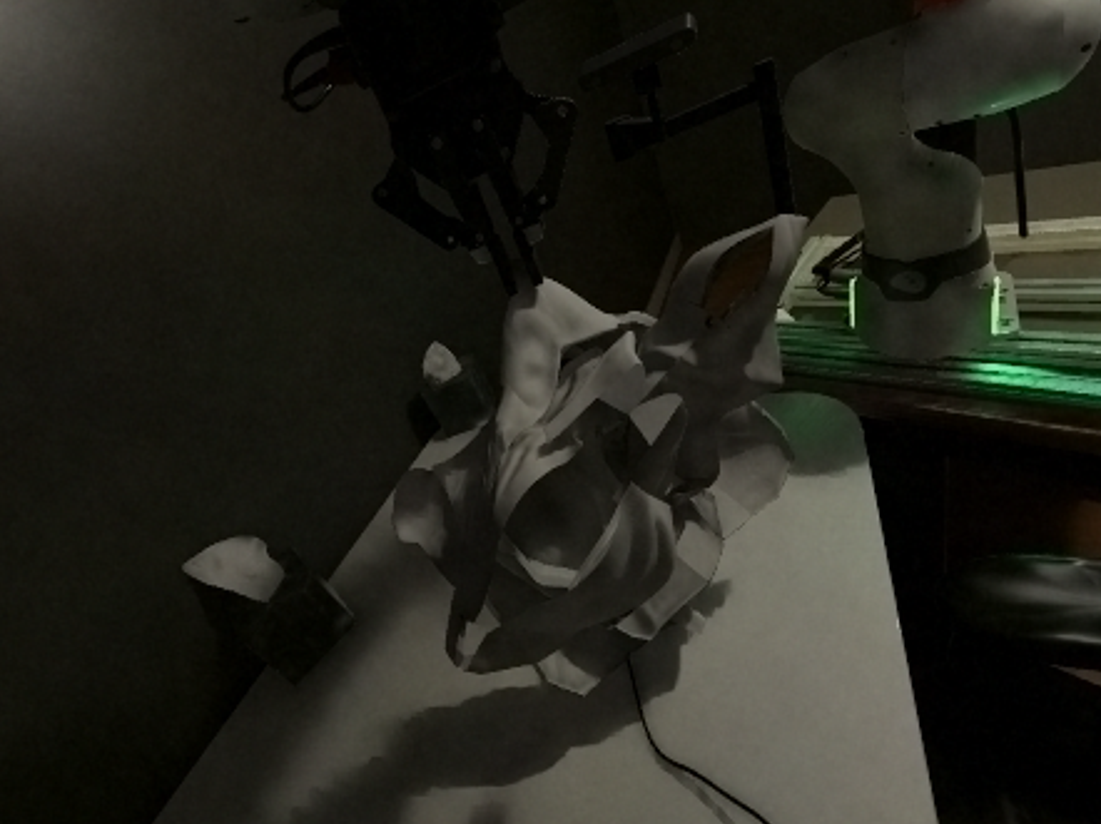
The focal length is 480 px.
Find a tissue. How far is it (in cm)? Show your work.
Location: (212, 563)
Opposite edges: (202, 550), (283, 577)
Span in the image = sqrt((283 - 202)^2 + (577 - 550)^2) = 85 px
Actual span: about 12.2 cm
Depth = focal length * actual span / span in the image = 480 * 12.2 / 85 = 68.9 cm
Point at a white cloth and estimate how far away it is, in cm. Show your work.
Location: (668, 451)
Opposite edges: (495, 671), (715, 241)
Span in the image = sqrt((715 - 495)^2 + (671 - 241)^2) = 483 px
Actual span: about 21.4 cm
Depth = focal length * actual span / span in the image = 480 * 21.4 / 483 = 21.3 cm
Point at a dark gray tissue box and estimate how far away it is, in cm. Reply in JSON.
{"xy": [277, 638], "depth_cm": 65.4}
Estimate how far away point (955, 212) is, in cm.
53.6
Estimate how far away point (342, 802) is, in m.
0.524
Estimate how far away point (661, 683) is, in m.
0.492
